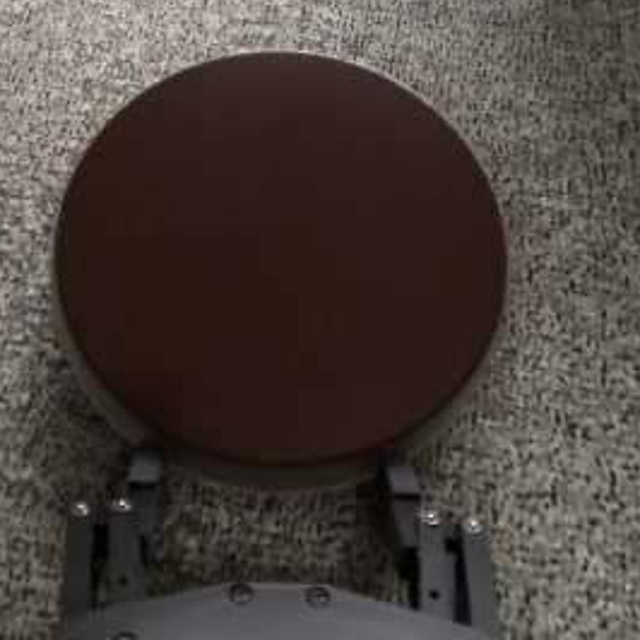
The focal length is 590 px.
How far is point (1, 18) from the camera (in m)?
0.241
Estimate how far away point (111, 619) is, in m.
0.118
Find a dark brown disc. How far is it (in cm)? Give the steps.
Position in the image: (297, 359)
Opposite edges: (53, 243), (505, 300)
Apparent size = sqrt((505 - 53)^2 + (300 - 243)^2) = 456 px
True size: about 14.0 cm
Depth = focal length * true size / apparent size = 590 * 14.0 / 456 = 18.1 cm
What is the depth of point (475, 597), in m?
0.129
